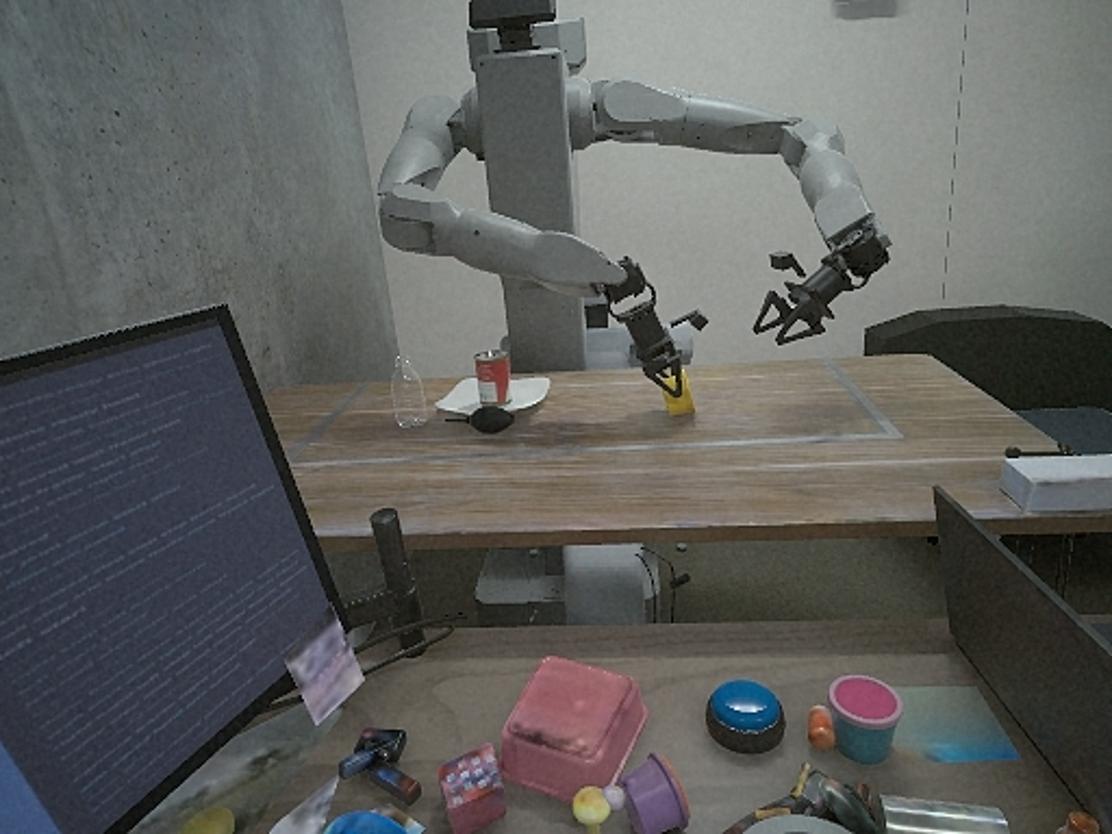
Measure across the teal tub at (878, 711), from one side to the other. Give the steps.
True span ≈ 6.3 cm
Edges: (832, 719), (898, 719)
Span in the image = 898 − 832 = 66 px
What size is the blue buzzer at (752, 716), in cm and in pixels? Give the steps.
True span ≈ 8.2 cm
Edges: (706, 716), (784, 716)
Span in the image = 784 − 706 = 78 px
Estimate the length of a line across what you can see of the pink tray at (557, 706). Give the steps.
True span ≈ 14.6 cm
Edges: (549, 795), (596, 666)
Span in the image = √((596 − 549)² + (795 − 666)²) = 137 px
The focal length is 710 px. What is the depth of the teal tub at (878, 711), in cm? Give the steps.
Depth = focal length × true span / span in the image = 710 × 6.3 / 66 = 67.8 cm
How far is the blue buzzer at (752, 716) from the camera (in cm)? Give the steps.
Depth = focal length × true span / span in the image = 710 × 8.2 / 78 = 74.6 cm
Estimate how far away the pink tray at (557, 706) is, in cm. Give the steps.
Depth = focal length × true span / span in the image = 710 × 14.6 / 137 = 75.7 cm
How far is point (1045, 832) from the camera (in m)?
0.647
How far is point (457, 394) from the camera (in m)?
1.503
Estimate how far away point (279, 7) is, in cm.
180.6
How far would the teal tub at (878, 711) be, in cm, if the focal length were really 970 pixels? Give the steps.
Depth = focal length × true span / span in the image = 970 × 6.3 / 66 = 92.6 cm
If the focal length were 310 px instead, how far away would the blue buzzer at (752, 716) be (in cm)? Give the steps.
Depth = focal length × true span / span in the image = 310 × 8.2 / 78 = 32.6 cm
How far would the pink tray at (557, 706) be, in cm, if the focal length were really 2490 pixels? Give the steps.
Depth = focal length × true span / span in the image = 2490 × 14.6 / 137 = 265.4 cm
